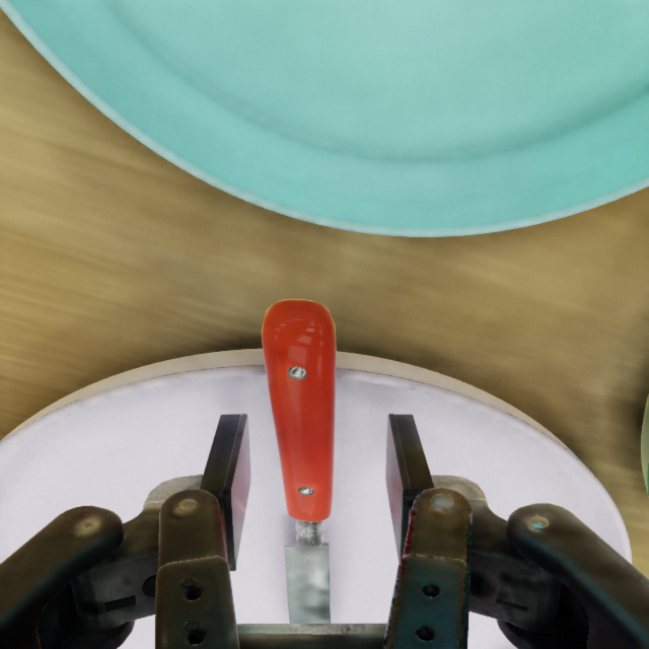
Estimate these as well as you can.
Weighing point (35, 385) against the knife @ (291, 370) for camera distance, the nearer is the knife @ (291, 370).
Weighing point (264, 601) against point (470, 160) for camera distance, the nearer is point (470, 160).
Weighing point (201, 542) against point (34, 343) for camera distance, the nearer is point (201, 542).
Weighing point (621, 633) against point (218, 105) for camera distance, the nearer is point (621, 633).
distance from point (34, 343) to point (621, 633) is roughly 0.16 metres
